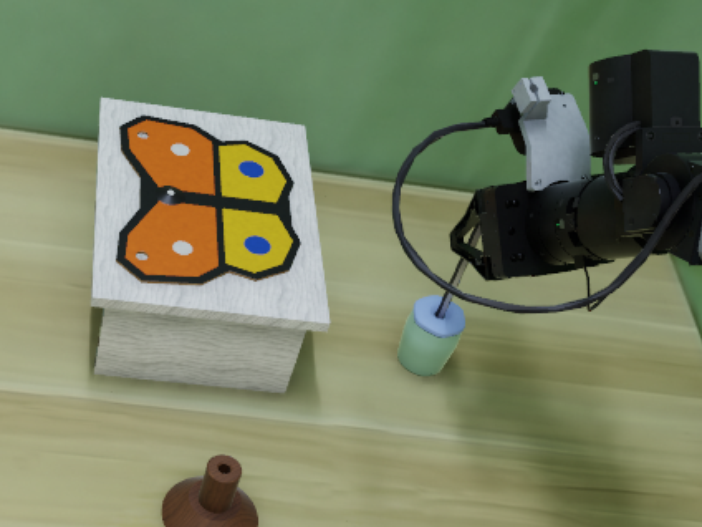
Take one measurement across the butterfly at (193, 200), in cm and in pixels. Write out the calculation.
Actual size ≈ 12.7 cm
Edge pixels: (139, 199), (289, 203)
Size in the image = √((289 − 139)² + (203 − 199)²) = 150 px
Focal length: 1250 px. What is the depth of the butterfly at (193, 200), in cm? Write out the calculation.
Depth = focal length × actual size ÷ size in the image = 1250 × 12.7 ÷ 150 = 105.8 cm
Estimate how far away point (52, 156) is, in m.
1.19
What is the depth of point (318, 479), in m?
0.99
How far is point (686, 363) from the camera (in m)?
1.17
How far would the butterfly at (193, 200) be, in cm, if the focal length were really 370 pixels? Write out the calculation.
Depth = focal length × actual size ÷ size in the image = 370 × 12.7 ÷ 150 = 31.3 cm
